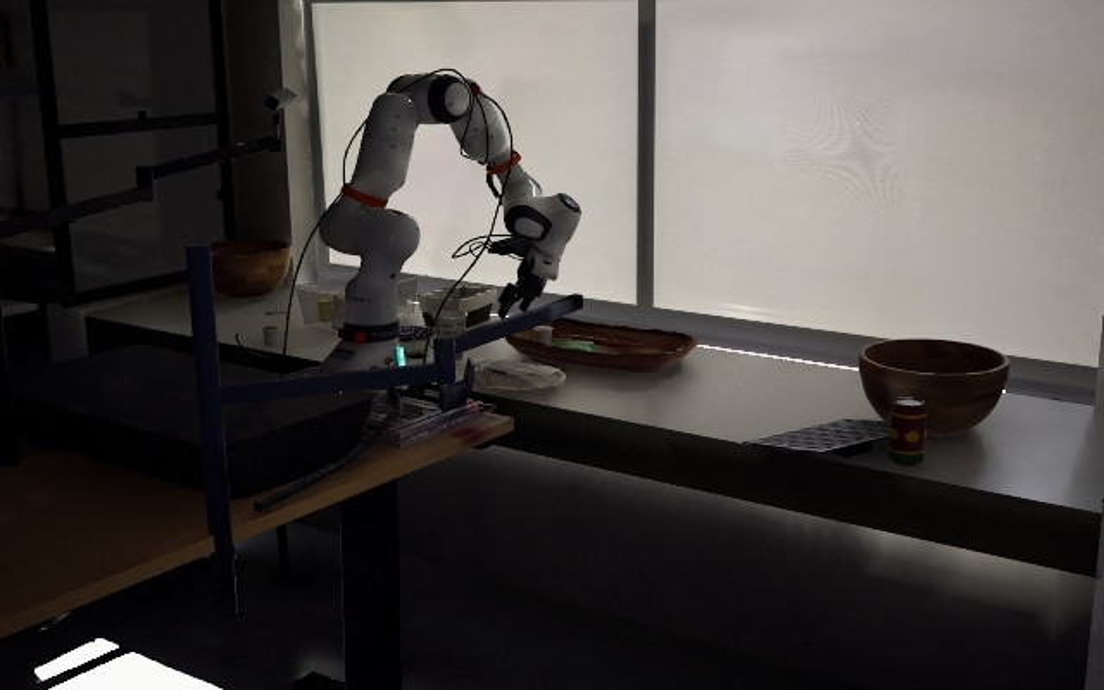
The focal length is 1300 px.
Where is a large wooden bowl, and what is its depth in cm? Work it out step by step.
Pixel: (956, 378)
Edge pixels: (862, 387), (1003, 387)
Apparent size = 1003 - 862 = 141 px
True size ≈ 27.5 cm
Distance from the camera = focal length * true size / apparent size = 1300 * 27.5 / 141 = 253.5 cm
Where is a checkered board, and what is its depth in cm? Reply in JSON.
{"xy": [842, 435], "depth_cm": 256.6}
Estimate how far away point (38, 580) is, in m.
1.97
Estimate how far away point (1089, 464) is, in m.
2.48
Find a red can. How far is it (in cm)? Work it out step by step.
Pixel: (901, 414)
Edge pixels: (905, 465), (909, 396)
Apparent size = sqrt((909 - 905)^2 + (465 - 396)^2) = 69 px
True size ≈ 13.2 cm
Distance from the camera = focal length * true size / apparent size = 1300 * 13.2 / 69 = 248.7 cm
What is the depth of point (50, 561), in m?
2.04
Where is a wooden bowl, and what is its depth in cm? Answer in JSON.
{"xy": [232, 266], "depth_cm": 390.2}
